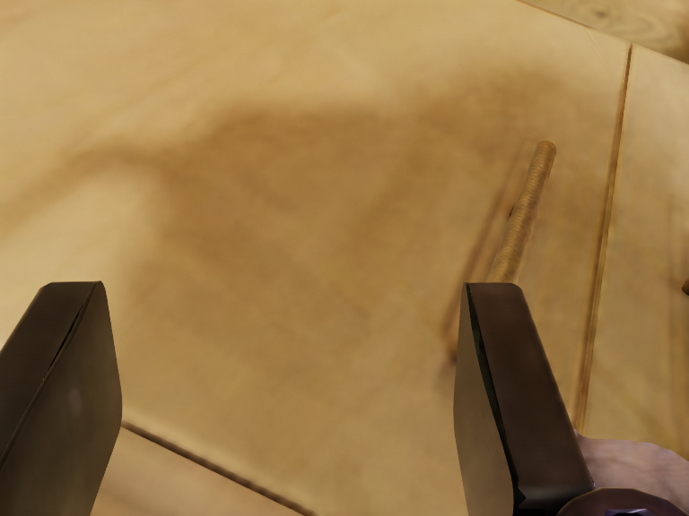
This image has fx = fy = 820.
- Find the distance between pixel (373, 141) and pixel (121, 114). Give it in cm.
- ~13.0 cm
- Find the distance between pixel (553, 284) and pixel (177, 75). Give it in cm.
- ~22.2 cm
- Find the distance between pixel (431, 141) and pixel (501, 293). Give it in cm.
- ~37.0 cm
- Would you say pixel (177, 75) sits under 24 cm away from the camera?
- no
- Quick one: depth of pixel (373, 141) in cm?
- ~43.7 cm
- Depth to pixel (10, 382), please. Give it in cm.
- ~8.0 cm
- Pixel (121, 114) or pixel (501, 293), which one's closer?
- pixel (501, 293)
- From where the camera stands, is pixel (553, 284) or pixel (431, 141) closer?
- pixel (553, 284)
